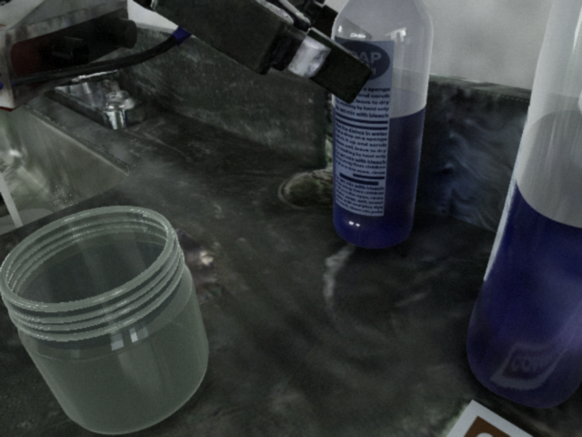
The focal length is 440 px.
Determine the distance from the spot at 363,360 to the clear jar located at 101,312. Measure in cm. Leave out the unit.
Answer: 13.7
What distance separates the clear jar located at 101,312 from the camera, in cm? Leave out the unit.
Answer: 16.0
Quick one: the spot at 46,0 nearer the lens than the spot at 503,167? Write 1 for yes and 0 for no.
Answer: 1
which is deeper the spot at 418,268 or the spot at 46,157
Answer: spot at 46,157
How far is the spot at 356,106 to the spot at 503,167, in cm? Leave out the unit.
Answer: 11.6
